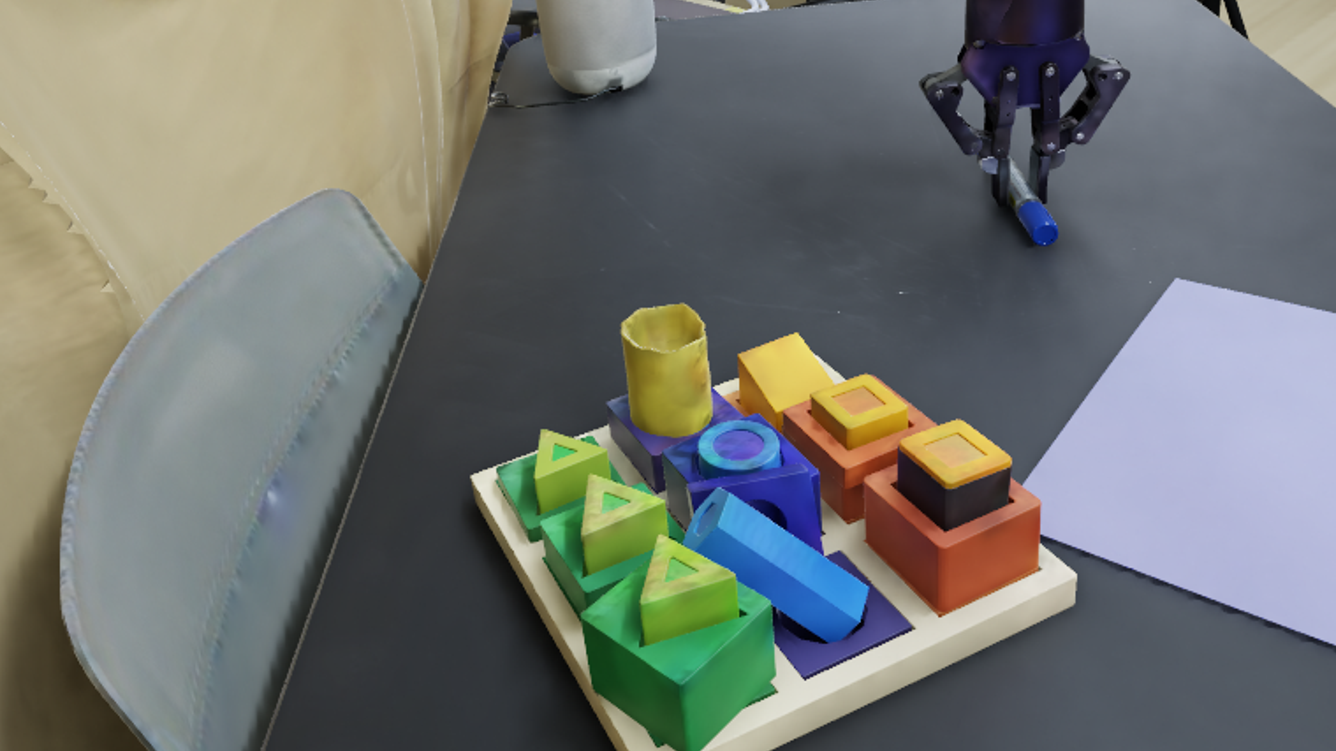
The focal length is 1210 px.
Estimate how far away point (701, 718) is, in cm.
46.6
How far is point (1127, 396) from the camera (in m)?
0.66
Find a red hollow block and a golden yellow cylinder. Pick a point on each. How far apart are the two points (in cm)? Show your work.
Red hollow block: pixel (951, 567), depth ≈ 50.8 cm
Golden yellow cylinder: pixel (648, 342), depth ≈ 62.8 cm
Difference across the image ≈ 14.4 cm
Depth difference = 62.8 − 50.8 = 12.0 cm
Straight-line distance = √(difference across the image² + depth difference²) = √(14.4² + 12.0²) = 18.7 cm
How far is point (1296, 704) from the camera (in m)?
0.48
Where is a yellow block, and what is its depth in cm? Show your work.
Position in the image: (877, 414)
Edge pixels: (820, 425), (895, 397)
Apparent size = √((895 − 820)² + (425 − 397)²) = 80 px
Actual size ≈ 3.8 cm
Distance from the camera = focal length × actual size / apparent size = 1210 × 3.8 / 80 = 57.5 cm
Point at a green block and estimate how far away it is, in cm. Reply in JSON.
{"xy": [678, 697], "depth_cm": 45.5}
